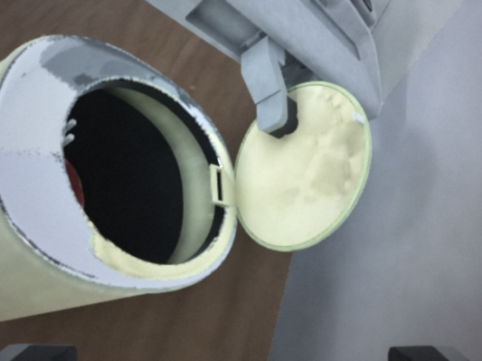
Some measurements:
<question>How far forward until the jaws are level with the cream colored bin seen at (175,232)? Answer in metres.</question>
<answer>0.115</answer>
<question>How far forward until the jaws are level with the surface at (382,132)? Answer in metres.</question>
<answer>0.256</answer>
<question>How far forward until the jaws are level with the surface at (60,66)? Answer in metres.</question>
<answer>0.053</answer>
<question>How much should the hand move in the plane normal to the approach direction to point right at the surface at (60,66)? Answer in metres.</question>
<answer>left by 0.072 and up by 0.094</answer>
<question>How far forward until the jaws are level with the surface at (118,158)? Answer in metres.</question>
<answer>0.143</answer>
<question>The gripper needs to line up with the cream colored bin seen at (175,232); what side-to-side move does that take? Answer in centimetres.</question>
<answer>left by 3.8</answer>
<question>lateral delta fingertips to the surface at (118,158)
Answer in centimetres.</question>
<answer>left by 8.3</answer>
